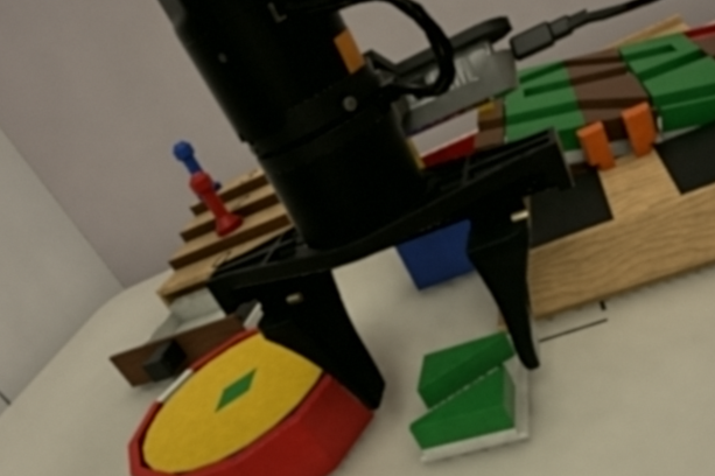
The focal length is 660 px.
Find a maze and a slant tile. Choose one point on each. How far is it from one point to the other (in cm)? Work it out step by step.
Maze: at (656, 210), depth ≈ 32.3 cm
Slant tile: at (463, 376), depth ≈ 33.3 cm
Difference across the image ≈ 12.4 cm
Depth difference = 33.3 − 32.3 = 1.0 cm
Distance = √(difference across the image² + depth difference²) = √(12.4² + 1.0²) = 12.4 cm
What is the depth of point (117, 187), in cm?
87.1
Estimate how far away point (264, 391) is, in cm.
37.0
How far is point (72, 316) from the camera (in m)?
0.85
